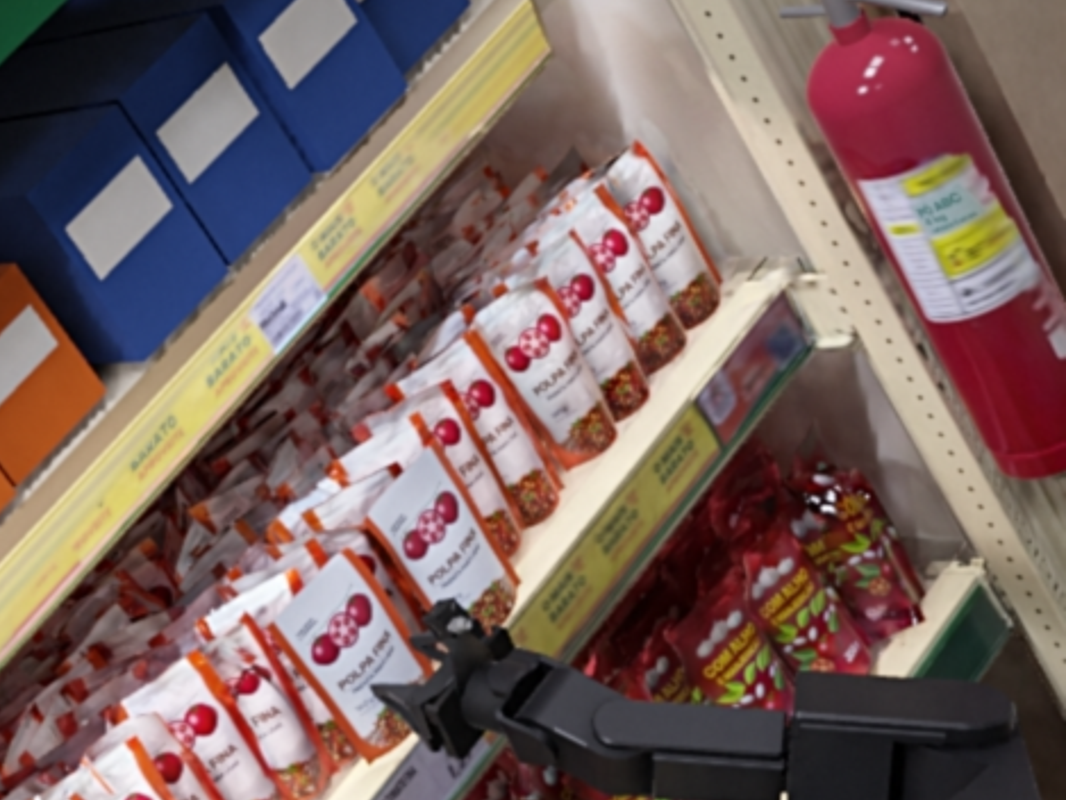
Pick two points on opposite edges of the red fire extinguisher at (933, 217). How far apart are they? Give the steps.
True size ≈ 12.2 cm
Endpoints: (877, 240), (1011, 187)
Apparent size = √((1011 - 877)² + (240 - 187)²) = 144 px
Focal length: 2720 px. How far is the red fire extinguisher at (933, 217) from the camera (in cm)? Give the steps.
Distance from the camera = focal length · true size / apparent size = 2720 · 12.2 / 144 = 230.4 cm
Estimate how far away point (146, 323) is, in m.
2.347
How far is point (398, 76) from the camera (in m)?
2.473
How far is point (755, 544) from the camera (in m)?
2.666
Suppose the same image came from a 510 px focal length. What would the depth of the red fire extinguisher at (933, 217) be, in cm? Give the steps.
Distance from the camera = focal length · true size / apparent size = 510 · 12.2 / 144 = 43.2 cm
